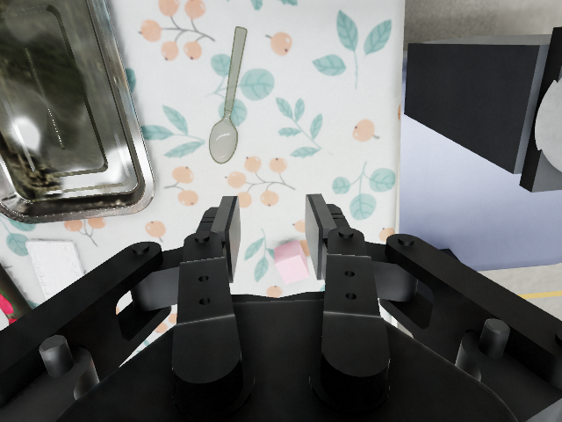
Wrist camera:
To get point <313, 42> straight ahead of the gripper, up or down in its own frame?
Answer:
up
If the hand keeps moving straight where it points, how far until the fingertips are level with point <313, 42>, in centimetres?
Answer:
approximately 24.5 centimetres
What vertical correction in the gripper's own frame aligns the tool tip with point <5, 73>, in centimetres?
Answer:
up 4.9 centimetres
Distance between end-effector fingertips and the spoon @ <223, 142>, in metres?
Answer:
approximately 0.255 metres
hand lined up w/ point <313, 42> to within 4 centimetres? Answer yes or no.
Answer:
no
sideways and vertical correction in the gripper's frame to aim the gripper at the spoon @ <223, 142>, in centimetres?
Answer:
left 5.0 centimetres and down 2.3 centimetres
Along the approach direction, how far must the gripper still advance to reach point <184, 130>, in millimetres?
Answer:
approximately 250 millimetres
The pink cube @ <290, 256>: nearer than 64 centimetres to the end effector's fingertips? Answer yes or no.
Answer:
yes
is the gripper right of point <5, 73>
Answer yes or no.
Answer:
yes
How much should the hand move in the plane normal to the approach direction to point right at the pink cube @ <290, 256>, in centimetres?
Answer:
right 2.4 centimetres and down 15.4 centimetres
